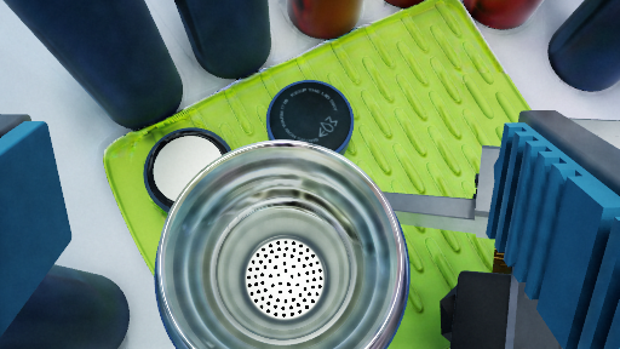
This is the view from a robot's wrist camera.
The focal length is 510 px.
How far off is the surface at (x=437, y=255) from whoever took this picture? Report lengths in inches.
14.5

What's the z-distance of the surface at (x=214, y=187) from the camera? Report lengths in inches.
4.8

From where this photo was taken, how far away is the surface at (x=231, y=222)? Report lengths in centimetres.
13.6

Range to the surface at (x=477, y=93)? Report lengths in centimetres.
40.5

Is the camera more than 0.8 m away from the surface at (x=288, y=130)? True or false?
False.

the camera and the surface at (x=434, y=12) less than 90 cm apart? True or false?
True.

